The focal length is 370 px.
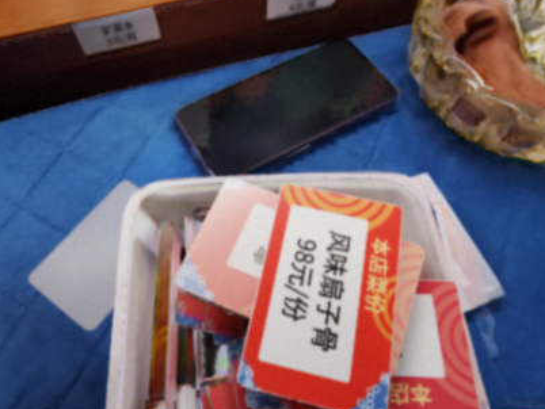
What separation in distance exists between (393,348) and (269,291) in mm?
52

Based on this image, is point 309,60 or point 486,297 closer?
point 486,297

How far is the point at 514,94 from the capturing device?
0.844 ft

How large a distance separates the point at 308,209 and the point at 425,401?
0.289ft

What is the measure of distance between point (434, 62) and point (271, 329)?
0.736 ft

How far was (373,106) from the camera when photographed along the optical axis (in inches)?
11.99

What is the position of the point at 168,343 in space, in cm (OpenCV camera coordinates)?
(-5.0, 6.7, 16.9)

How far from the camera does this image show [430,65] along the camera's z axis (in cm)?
27.9

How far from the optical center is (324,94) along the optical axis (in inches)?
12.09

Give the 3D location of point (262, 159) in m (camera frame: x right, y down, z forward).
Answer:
(-0.009, -0.032, 0.274)

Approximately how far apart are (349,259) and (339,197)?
0.097 ft

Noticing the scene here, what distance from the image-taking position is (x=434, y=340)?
0.501ft

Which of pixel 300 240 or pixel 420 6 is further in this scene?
pixel 420 6

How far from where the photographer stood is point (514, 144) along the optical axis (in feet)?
0.877

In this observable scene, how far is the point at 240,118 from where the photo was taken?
290 millimetres

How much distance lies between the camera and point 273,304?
0.473ft

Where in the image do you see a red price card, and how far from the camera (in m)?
(334, 295), 0.148 m

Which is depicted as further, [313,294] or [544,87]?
[544,87]

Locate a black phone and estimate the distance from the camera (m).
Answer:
(262, 141), 0.281 m
